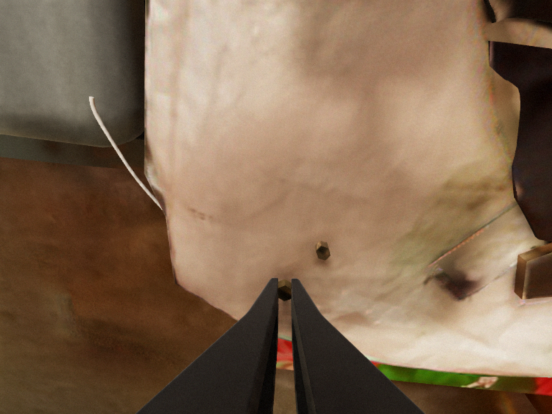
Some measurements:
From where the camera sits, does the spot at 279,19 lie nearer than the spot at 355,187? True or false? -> True.
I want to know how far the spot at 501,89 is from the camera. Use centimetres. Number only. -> 8.1
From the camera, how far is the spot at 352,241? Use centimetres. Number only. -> 10.7
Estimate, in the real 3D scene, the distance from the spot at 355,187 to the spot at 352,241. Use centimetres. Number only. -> 2.3
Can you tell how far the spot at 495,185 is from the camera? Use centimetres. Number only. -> 9.4
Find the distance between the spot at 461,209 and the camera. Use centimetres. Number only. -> 9.8
